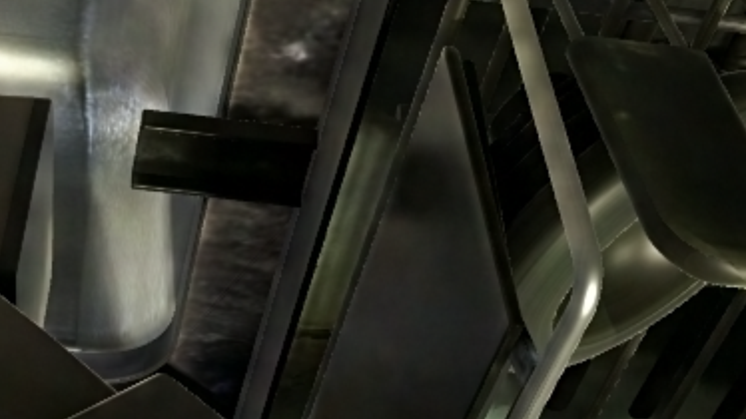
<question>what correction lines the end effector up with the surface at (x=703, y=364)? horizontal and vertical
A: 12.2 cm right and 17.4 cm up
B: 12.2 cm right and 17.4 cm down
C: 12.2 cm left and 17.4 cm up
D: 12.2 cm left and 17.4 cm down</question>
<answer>B: 12.2 cm right and 17.4 cm down</answer>
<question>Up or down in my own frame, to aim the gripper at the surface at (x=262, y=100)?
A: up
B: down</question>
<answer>B: down</answer>
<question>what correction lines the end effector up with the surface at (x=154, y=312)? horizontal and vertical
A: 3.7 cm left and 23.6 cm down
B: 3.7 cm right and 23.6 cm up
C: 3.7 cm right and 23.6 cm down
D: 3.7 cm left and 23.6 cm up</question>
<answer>A: 3.7 cm left and 23.6 cm down</answer>
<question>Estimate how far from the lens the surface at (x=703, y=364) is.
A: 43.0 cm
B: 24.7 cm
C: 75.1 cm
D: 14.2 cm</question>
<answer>A: 43.0 cm</answer>
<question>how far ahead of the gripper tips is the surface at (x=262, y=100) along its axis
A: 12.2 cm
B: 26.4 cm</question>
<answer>B: 26.4 cm</answer>
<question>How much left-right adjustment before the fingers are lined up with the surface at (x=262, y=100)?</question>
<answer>0.3 cm left</answer>
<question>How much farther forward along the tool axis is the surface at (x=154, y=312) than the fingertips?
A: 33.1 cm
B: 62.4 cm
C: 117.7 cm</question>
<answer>A: 33.1 cm</answer>
